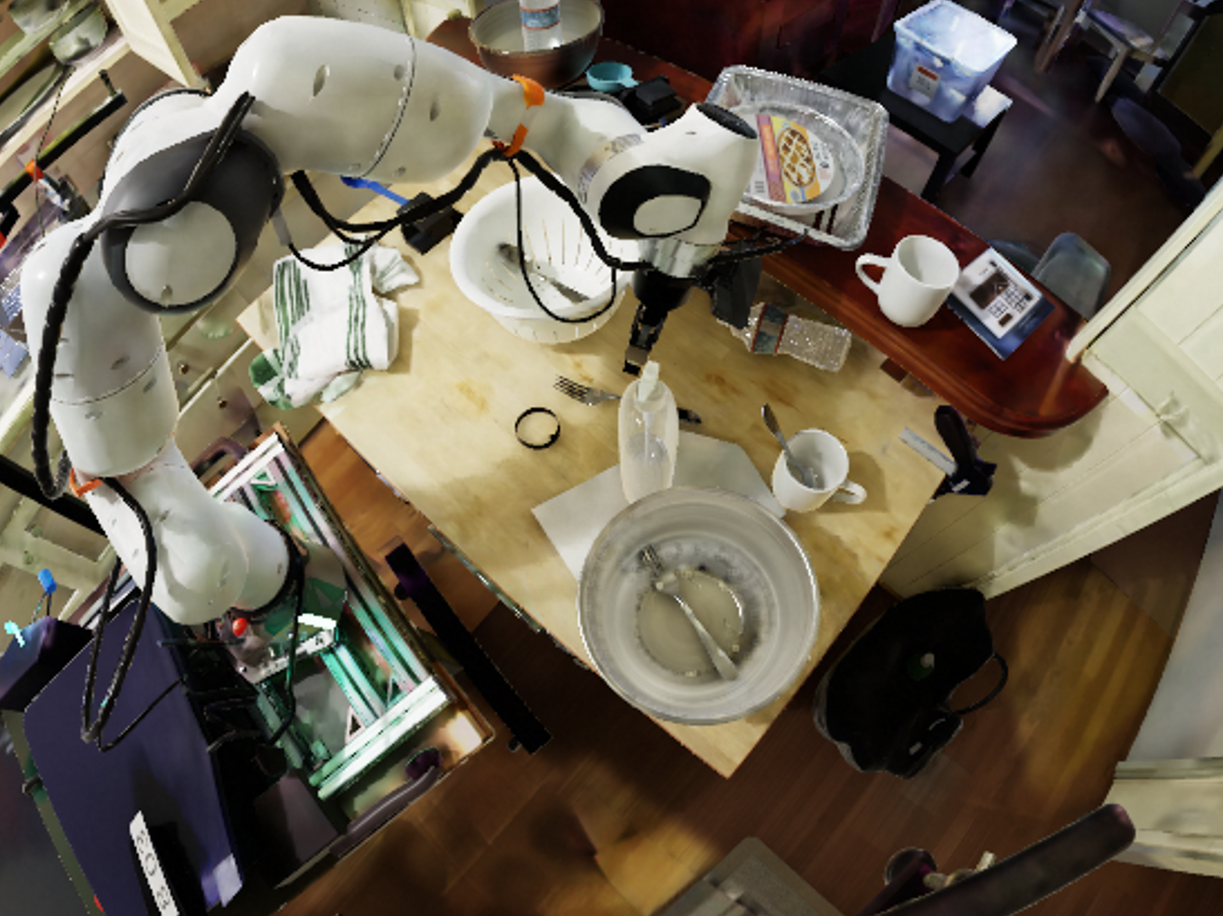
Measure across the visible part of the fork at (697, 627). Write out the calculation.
True size ≈ 19.2 cm
Edges: (643, 549), (734, 680)
Apparent size = √((734 - 643)² + (680 - 549)²) = 160 px
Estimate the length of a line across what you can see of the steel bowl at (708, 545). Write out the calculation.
True size ≈ 25.7 cm
Edges: (576, 605), (819, 605)
Apparent size = 819 - 576 = 243 px
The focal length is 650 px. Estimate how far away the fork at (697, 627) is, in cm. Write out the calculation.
Depth = focal length × true size / apparent size = 650 × 19.2 / 160 = 78.0 cm
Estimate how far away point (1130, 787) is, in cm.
149.6
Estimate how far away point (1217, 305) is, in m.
0.551
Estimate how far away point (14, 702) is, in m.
0.638
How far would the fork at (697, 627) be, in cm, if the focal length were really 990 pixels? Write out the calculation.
Depth = focal length × true size / apparent size = 990 × 19.2 / 160 = 118.8 cm
